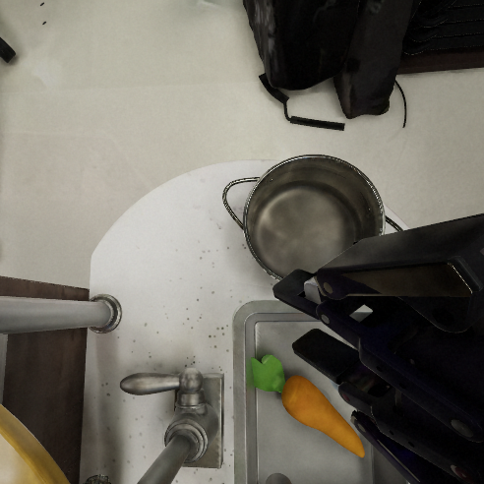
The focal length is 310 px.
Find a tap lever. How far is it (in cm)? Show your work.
Pixel: (144, 384)
Edge pixels: (125, 392), (202, 385)
Size in the image = √((202 - 125)² + (392 - 385)²) = 77 px
Physical size ≈ 7.2 cm
Depth = focal length · physical size / size in the image = 310 · 7.2 / 77 = 29.0 cm
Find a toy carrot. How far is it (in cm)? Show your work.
Pixel: (326, 418)
Edge pixels: (251, 359), (363, 448)
Size in the image = √((363 - 251)² + (448 - 359)²) = 143 px
Physical size ≈ 16.3 cm
Depth = focal length · physical size / size in the image = 310 · 16.3 / 143 = 35.3 cm
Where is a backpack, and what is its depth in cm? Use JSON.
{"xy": [312, 21], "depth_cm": 77.6}
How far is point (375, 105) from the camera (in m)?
0.890
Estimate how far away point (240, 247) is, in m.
0.357
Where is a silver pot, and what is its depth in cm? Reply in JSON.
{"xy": [314, 193], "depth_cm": 35.3}
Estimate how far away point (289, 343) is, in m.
0.401
